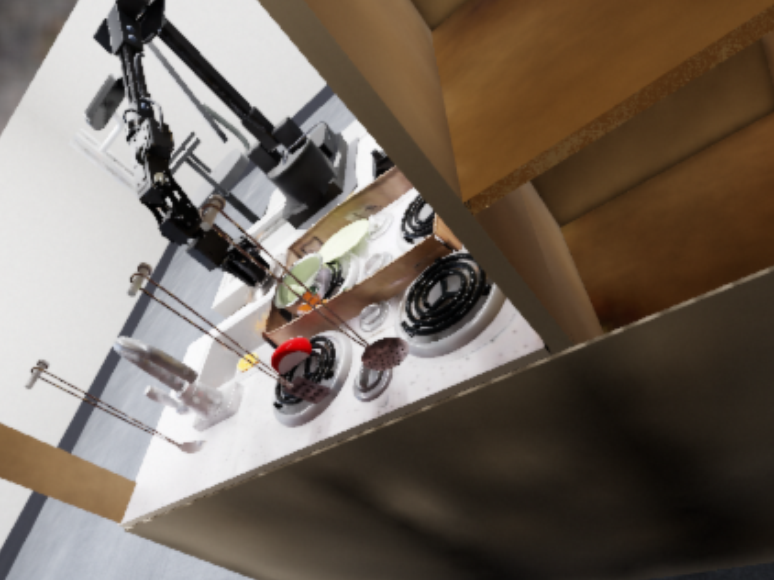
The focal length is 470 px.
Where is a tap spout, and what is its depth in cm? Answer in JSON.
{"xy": [127, 349], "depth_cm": 55.6}
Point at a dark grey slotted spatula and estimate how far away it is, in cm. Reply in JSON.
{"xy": [314, 391], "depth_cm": 47.0}
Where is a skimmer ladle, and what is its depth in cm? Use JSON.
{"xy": [398, 351], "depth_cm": 40.7}
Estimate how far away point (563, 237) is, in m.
0.673
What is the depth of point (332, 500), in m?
0.587
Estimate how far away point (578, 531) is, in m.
0.600
